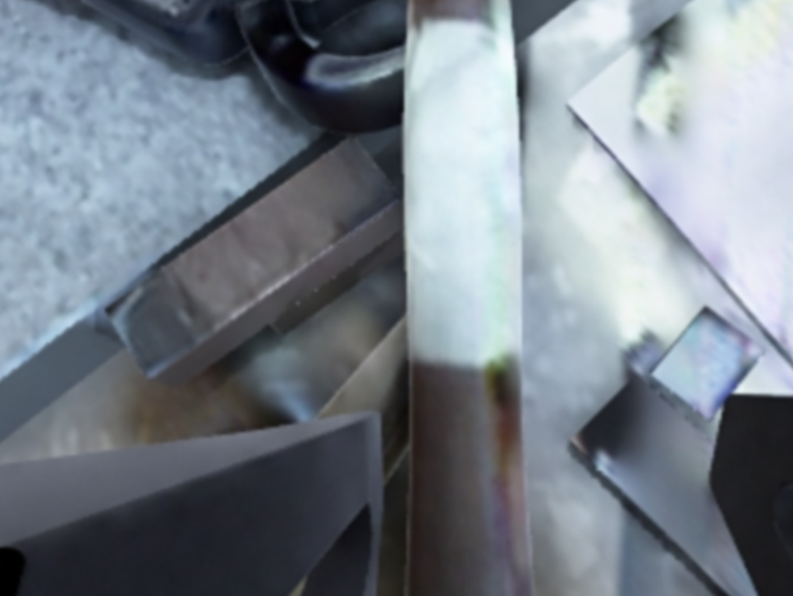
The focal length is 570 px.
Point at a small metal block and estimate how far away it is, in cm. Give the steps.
Position in the image: (198, 298)
Opposite edges: (136, 362), (391, 185)
Size in the image = sqrt((391 - 136)**2 + (362 - 185)**2) = 310 px
Physical size ~ 7.3 cm
Distance = focal length * physical size / size in the image = 570 * 7.3 / 310 = 13.4 cm
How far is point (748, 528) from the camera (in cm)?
7.1
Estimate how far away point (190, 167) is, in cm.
14.8
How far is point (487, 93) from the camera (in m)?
0.11
